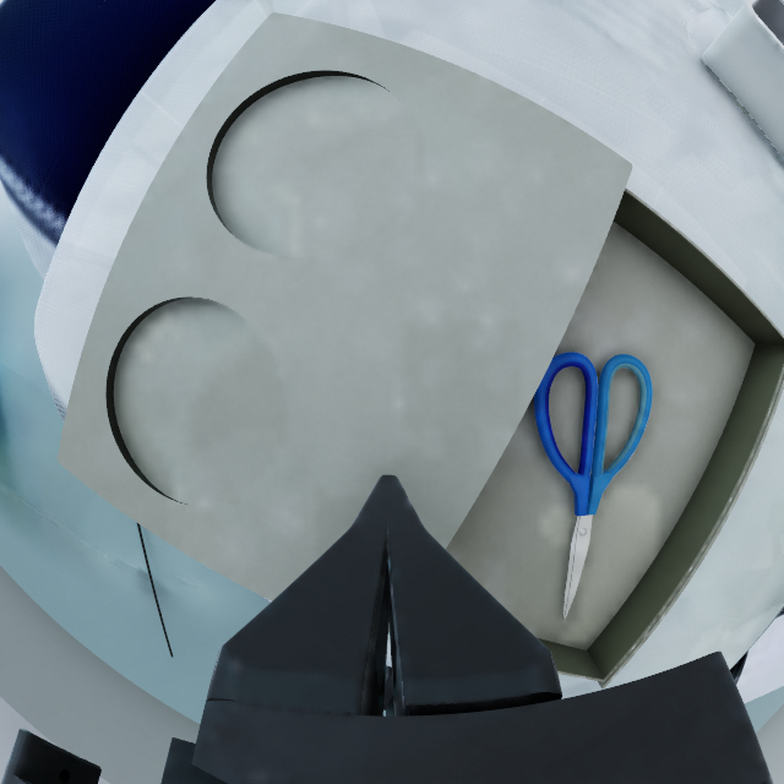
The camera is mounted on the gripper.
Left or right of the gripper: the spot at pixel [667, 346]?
right
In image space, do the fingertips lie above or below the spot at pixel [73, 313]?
Below.
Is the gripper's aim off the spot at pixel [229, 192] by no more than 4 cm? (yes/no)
No.
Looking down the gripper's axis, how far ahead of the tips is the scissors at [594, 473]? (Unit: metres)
0.054
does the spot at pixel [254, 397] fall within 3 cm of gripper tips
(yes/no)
No.
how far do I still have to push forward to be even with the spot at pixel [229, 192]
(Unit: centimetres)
7.4
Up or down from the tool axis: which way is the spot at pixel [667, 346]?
up
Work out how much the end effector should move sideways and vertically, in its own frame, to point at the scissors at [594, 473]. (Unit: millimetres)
104 right, 44 down
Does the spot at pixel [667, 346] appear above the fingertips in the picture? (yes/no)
Yes.
